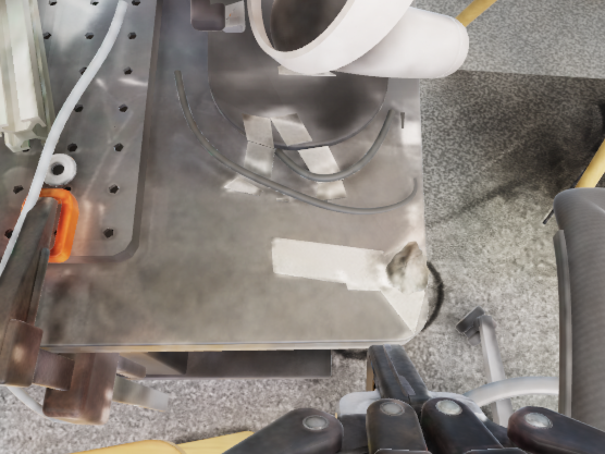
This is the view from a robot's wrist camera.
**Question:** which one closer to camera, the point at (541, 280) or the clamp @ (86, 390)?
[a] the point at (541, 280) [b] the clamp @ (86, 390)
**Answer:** b

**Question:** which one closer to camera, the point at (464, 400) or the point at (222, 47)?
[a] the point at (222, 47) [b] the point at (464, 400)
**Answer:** b

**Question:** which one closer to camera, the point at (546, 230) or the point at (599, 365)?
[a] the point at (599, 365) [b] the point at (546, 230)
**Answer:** a

